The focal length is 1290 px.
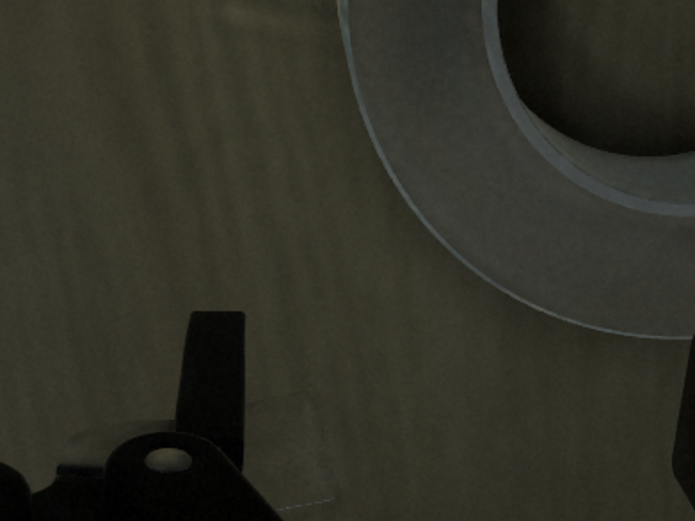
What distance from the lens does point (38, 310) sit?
278mm

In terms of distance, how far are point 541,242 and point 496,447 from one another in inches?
2.66

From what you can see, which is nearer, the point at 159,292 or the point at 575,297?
the point at 575,297

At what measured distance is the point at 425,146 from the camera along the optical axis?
238 millimetres

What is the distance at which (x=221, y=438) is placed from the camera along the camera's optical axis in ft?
0.431

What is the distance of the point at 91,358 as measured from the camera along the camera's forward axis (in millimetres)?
283

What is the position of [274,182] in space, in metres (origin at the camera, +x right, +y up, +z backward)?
(-0.015, 0.016, -0.270)

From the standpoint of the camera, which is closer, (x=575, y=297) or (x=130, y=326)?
(x=575, y=297)

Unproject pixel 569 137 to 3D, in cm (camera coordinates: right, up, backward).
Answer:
(4.6, 2.5, -27.0)

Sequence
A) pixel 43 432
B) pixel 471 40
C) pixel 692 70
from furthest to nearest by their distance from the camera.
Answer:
pixel 43 432
pixel 692 70
pixel 471 40

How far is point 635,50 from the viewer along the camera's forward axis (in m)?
0.264

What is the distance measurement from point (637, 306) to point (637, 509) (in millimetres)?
72

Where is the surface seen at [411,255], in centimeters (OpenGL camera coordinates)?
(1.4, 0.1, -27.8)

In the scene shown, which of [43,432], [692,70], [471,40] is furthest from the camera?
[43,432]

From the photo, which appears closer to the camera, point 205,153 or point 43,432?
point 205,153

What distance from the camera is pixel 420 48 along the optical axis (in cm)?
23.2

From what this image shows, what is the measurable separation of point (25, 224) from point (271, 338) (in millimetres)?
58

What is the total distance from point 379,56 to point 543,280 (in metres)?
0.054

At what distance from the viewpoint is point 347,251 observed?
0.908ft

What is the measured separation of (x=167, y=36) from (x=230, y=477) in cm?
15.6

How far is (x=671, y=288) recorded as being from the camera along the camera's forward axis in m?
0.251

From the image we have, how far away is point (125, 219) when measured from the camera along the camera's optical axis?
0.271m
